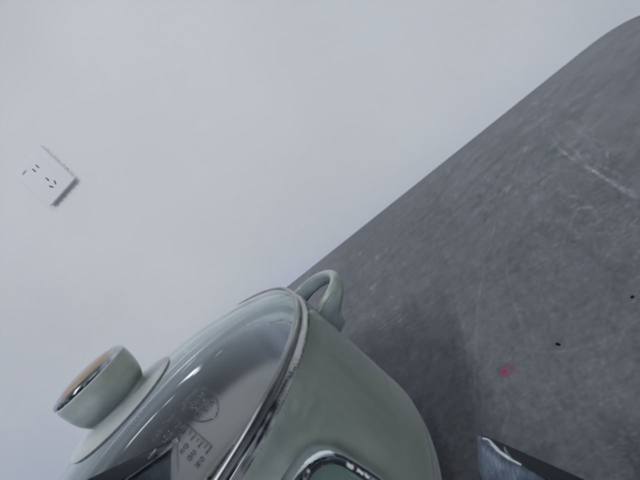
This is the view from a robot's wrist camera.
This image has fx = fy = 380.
Is the surface at (x=269, y=432) beyond where the jaws end up after a 70 mm advance along their pointing direction?
Answer: No.
State the lateral offset of the surface at (x=586, y=375) with respect to the gripper tips. Answer in a sentence.
Answer: It comes to 151 mm right.
Would you say the surface at (x=269, y=432) is left or right of the gripper? Tell me briefly.
Answer: Should be left.
Distance the end effector must still advance to come level with the surface at (x=544, y=453)? Tell me briefly.
Answer: 86 mm more.
Moving forward 41 mm along where it's aimed, does the hand stay short of the surface at (x=586, y=375)?
Answer: Yes.
